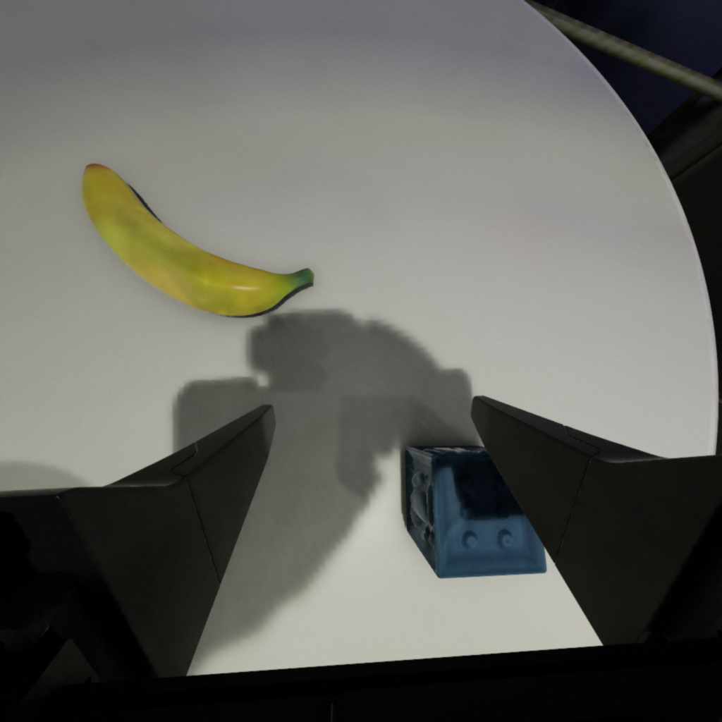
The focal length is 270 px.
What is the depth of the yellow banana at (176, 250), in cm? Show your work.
Physical size ≈ 14.2 cm
Edge pixels: (83, 204), (278, 302)
Size in pixels = √((278 - 83)² + (302 - 204)²) = 218 px
Depth = focal length · physical size / size in pixels = 270 · 14.2 / 218 = 17.6 cm
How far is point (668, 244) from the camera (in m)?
0.252
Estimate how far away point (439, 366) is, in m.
0.201
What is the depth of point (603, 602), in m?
0.063
